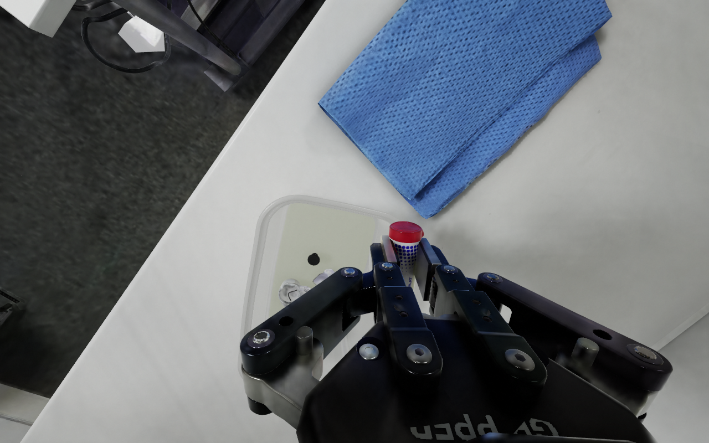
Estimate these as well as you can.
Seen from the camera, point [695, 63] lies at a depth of 229 mm.
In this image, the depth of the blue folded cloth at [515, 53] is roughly 199 mm.
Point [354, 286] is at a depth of 110 mm.
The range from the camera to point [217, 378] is 279 mm.
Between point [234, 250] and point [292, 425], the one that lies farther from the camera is point [234, 250].
